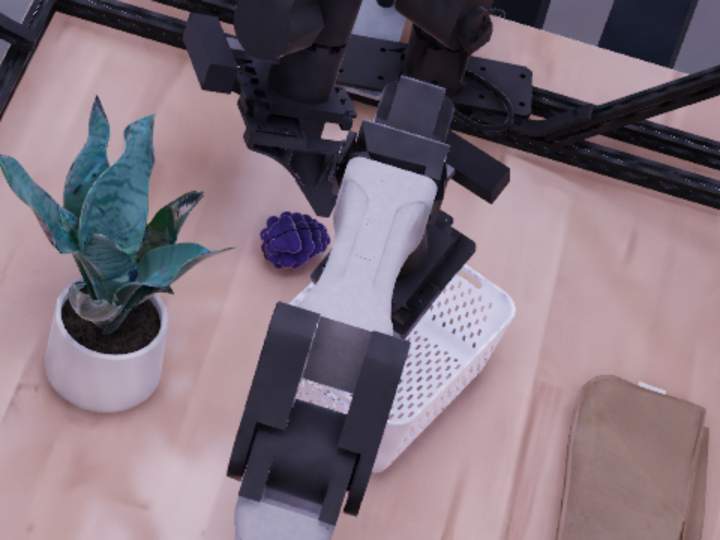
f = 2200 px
**How far from the camera would you say the green plant at [84, 357] is? Answer in metres. Leave out the unit.**
1.79

**What's the camera depth reading for the white basket at [501, 320]? Answer in metres. Leave out the unit.**
1.91

**Of point [642, 83] and point [317, 536], which is a longer way from the camera?**
point [642, 83]

**Find the depth of point [11, 90]. Answer in metres. Leave out the unit.**
2.04

**Give me the depth of point [294, 261]. Answer in metres. Leave out the unit.**
1.97

